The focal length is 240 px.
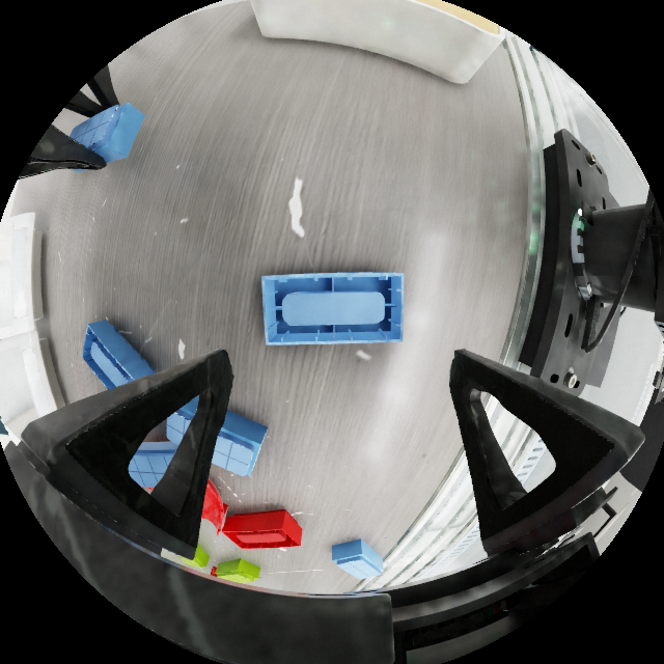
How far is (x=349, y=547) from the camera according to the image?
0.551ft

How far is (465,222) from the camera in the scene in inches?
4.70

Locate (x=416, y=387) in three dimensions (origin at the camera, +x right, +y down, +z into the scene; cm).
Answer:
(5.2, 3.4, 14.0)

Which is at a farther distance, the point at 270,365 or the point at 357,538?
the point at 357,538

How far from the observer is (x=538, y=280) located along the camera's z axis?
0.12 metres

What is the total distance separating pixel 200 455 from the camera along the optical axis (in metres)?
0.06

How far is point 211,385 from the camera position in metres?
0.07

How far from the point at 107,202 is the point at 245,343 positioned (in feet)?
0.56

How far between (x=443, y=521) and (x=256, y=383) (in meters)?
0.22

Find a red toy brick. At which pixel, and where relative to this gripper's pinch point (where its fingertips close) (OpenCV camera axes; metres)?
[272, 529], offset (-0.050, 0.141, 0.050)

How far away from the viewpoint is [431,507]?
162 mm

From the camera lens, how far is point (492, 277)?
126mm

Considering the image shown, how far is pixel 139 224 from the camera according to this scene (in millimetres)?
117

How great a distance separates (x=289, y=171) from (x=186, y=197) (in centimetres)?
6.8

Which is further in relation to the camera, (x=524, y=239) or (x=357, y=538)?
(x=357, y=538)

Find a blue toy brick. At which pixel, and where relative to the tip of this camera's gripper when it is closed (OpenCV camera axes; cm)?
(367, 310), offset (1.2, -2.3, 1.8)

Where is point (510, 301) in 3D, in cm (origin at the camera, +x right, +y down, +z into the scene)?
(11.9, -2.0, 12.9)

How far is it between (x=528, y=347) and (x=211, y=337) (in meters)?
0.21
